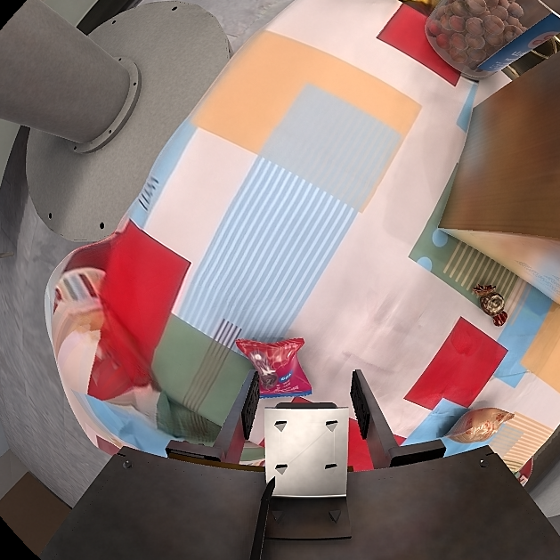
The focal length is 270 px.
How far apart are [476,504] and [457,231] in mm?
196

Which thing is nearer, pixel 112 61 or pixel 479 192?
pixel 479 192

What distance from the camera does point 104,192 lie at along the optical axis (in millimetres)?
365

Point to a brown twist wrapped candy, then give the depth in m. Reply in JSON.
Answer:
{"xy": [490, 304], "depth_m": 0.209}

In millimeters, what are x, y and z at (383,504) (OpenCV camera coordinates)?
(33, 77, 64)

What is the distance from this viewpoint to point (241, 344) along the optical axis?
224 mm

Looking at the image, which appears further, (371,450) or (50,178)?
(50,178)

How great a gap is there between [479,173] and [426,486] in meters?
0.216

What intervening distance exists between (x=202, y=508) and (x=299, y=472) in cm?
3.7

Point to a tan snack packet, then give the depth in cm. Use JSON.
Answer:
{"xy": [475, 422], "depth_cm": 20.7}

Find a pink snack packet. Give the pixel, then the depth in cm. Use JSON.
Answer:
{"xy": [271, 356], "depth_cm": 21.8}

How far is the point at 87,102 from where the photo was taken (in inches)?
10.08

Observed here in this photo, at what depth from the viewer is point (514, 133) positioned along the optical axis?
0.119m

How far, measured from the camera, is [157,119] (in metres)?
0.337

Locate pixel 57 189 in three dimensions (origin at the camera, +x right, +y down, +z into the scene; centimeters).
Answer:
(-43.4, -16.8, 37.3)

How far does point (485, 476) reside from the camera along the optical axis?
0.061m

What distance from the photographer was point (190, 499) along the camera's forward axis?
0.070 metres

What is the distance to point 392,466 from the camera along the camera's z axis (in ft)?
0.296

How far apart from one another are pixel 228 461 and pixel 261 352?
118 millimetres

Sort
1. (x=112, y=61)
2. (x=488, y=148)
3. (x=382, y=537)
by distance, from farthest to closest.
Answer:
(x=112, y=61) > (x=488, y=148) > (x=382, y=537)
